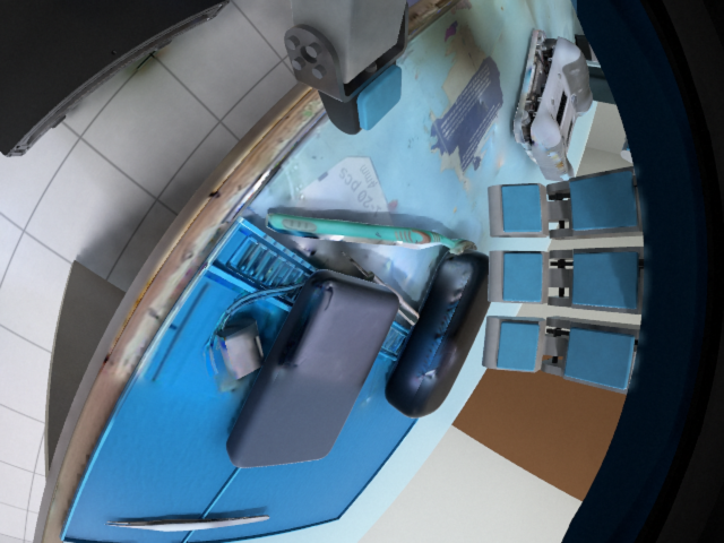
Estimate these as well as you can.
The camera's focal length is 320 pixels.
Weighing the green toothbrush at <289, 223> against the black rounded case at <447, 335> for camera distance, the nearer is the green toothbrush.
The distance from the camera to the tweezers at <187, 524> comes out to 152 mm.
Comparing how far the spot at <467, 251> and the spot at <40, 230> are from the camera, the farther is the spot at <40, 230>.
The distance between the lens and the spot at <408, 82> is 176 mm.
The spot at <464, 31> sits 194 mm from the camera.
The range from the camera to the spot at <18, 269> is 537 mm.
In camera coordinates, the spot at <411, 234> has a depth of 203 mm.
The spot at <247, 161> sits 137 mm from the camera.
